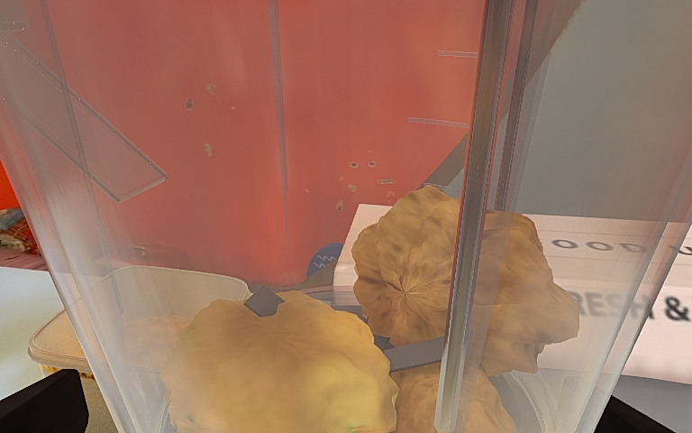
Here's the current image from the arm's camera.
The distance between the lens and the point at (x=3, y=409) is 8 cm.
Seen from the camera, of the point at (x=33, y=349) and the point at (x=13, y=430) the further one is the point at (x=33, y=349).
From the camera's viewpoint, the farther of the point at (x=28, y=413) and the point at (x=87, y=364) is the point at (x=87, y=364).
